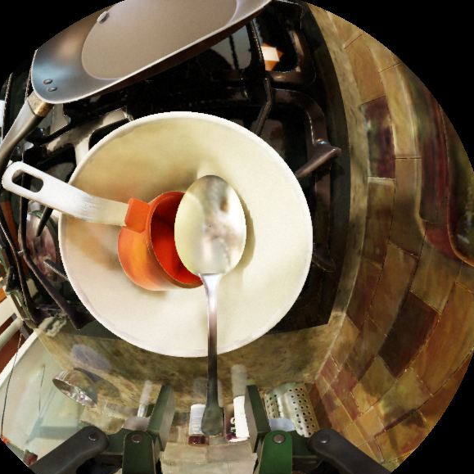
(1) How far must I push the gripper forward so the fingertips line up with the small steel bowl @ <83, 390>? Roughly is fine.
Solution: 16 cm
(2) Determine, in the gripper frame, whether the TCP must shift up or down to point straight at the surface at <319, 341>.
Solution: down
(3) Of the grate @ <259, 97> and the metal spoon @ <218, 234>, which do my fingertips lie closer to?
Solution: the metal spoon
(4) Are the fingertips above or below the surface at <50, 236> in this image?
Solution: below
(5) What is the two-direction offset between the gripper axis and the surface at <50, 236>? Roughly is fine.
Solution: 19 cm to the left, then 11 cm up
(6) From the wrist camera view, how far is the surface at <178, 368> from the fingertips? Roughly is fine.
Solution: 23 cm
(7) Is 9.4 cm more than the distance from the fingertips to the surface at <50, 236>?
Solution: no
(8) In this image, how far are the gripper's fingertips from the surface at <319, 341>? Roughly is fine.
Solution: 26 cm
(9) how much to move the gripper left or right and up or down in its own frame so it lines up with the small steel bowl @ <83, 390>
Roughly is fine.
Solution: 27 cm to the left, then 20 cm down
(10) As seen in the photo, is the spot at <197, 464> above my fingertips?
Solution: no
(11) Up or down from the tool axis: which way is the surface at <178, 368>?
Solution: down
